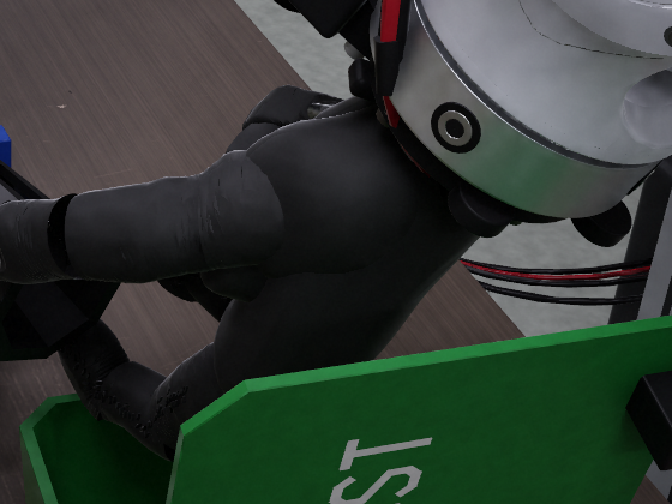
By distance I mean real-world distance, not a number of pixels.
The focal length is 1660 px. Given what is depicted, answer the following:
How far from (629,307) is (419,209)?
71.6cm

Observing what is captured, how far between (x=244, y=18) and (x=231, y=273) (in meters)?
0.541

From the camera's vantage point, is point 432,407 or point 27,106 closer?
point 432,407

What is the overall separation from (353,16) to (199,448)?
0.126m

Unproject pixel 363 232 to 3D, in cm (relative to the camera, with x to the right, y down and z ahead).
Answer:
(0.7, -0.5, 42.0)

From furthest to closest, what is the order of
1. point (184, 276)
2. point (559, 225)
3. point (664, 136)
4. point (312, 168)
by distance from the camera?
point (559, 225), point (184, 276), point (312, 168), point (664, 136)

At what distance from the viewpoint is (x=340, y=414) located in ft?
1.147

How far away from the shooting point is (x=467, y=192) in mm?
396

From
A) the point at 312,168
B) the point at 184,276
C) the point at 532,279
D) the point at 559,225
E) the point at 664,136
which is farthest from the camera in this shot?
the point at 559,225

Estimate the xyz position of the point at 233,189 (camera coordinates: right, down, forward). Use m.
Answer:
(-0.027, -0.016, 0.430)

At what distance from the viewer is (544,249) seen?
214.3 cm

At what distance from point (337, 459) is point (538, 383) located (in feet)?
0.155

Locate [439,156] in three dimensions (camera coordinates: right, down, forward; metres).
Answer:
(0.024, -0.022, 0.389)

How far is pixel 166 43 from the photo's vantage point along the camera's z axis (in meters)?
0.926

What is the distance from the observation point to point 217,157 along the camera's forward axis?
32.81 inches

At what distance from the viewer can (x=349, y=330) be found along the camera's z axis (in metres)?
0.443

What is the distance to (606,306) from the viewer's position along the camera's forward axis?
2053 mm

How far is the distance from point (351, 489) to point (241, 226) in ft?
0.279

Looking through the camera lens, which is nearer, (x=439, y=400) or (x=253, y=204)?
(x=439, y=400)

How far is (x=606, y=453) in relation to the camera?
0.400 m

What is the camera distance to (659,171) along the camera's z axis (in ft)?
3.477

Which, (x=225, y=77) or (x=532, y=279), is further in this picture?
(x=532, y=279)

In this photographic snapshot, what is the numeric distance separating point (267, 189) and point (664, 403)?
11.7cm
